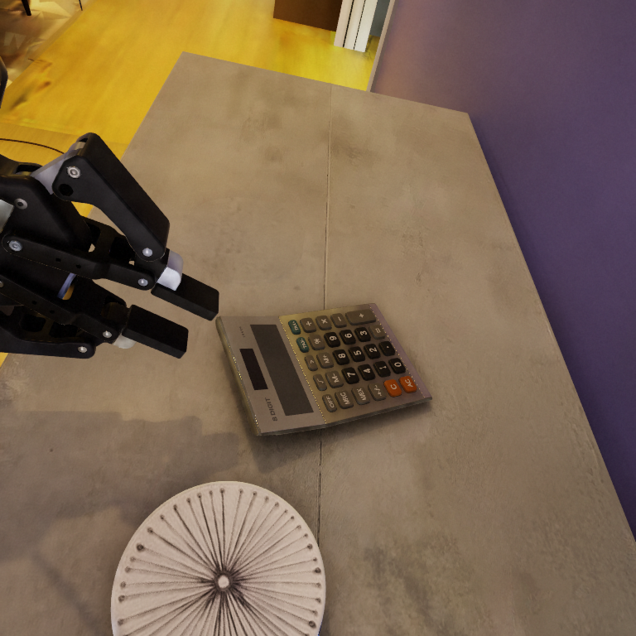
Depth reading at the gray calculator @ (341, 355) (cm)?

37.0 cm

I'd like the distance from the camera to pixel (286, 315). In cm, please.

38.7 cm

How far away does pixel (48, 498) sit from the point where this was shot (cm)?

27.8 cm

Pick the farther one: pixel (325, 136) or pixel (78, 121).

pixel (78, 121)

